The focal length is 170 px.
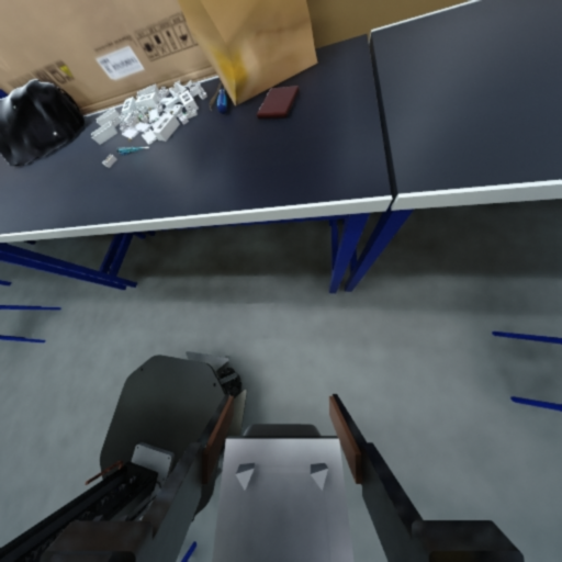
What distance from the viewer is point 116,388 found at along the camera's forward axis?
3.595 feet

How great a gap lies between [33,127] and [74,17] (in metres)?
0.405

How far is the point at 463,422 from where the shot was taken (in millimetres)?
715

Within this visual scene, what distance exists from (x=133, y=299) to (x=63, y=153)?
97.6cm

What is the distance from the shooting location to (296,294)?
1043mm

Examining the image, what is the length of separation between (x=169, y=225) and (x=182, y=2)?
0.439m

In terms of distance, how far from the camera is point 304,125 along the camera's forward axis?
400 mm

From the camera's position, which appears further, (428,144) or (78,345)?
(78,345)

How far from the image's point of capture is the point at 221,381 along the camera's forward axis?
27.70 inches

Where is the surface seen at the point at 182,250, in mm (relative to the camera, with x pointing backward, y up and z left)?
(-1356, 248, 806)

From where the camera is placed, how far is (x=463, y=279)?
882mm

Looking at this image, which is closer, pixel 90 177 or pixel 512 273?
pixel 90 177

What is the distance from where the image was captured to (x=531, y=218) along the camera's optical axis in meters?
0.906

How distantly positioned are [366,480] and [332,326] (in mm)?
914

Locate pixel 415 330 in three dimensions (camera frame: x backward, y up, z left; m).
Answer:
(-0.854, -0.258, -0.695)

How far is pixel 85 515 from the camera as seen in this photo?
17.38 inches

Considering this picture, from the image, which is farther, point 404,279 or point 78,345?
point 78,345
